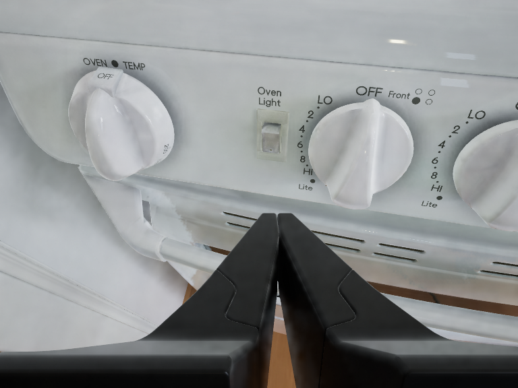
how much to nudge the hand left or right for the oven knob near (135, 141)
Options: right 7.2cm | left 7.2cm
left 7.2cm
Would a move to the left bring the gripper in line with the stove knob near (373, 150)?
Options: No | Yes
No
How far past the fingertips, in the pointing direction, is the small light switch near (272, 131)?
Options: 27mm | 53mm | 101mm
101mm
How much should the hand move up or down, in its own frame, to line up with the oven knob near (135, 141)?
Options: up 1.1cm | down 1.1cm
down 1.1cm
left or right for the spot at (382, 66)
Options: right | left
right
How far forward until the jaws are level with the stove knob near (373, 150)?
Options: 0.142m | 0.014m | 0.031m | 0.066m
0.066m
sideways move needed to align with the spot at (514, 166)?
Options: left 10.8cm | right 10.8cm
right 10.8cm
